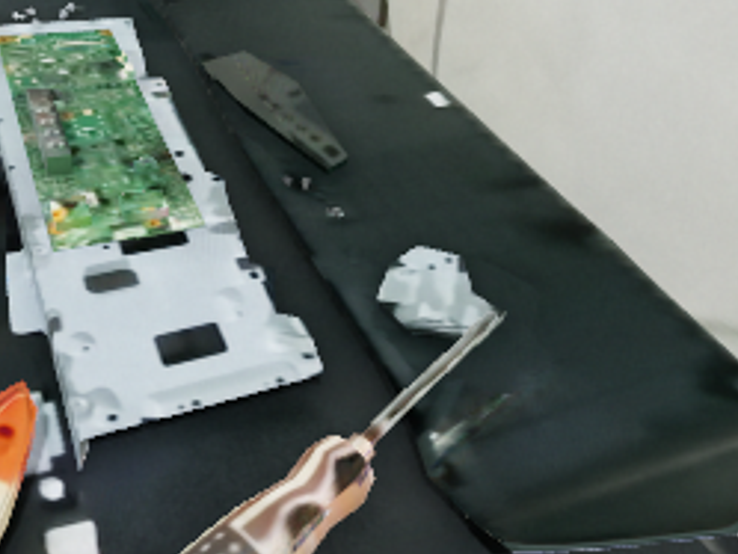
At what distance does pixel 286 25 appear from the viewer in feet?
2.175

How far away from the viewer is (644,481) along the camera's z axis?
0.352m

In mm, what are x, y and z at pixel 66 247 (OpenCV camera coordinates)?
(-150, -15, 423)

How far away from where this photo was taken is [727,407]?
0.414m

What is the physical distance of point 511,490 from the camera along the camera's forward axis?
359 millimetres

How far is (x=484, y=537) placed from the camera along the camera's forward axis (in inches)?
13.88

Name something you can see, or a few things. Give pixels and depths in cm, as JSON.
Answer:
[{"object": "green circuit board", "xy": [84, 134], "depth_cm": 49.8}, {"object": "black tv back cover", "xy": [671, 439], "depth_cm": 39.2}, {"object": "silvery metal plate", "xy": [220, 321], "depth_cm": 40.3}]

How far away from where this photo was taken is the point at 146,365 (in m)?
0.377

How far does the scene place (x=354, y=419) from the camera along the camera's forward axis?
387 millimetres

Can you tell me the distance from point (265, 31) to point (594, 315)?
13.82 inches

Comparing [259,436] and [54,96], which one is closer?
[259,436]

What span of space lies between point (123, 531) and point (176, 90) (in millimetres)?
336

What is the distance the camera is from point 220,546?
0.982ft

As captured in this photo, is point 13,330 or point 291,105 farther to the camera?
point 291,105

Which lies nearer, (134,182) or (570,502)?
(570,502)

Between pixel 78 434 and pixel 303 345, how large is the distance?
0.344 ft

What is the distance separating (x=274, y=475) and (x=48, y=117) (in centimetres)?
25.7

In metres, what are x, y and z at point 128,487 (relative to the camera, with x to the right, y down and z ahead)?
(-0.094, 0.082, 0.346)
